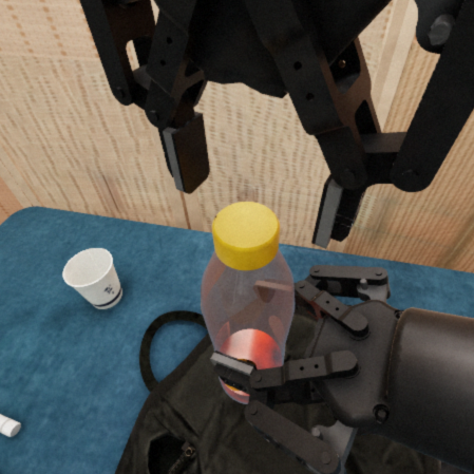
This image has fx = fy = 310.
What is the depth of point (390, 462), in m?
0.341
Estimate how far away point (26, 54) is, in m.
0.544
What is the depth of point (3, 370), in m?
0.471
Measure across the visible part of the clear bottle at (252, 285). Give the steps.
Real size: about 5.9 cm
Endpoints: (200, 285), (294, 285)
Size in pixels = 294 - 200 = 94 px
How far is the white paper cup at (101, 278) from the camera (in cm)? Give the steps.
Real size: about 10.2 cm
Endpoints: (74, 256), (121, 295)
Size in pixels = sqrt((121 - 74)^2 + (295 - 256)^2) = 61 px
Distance from the camera = focal length * real size / size in pixels = 310 * 10.2 / 61 = 51.8 cm
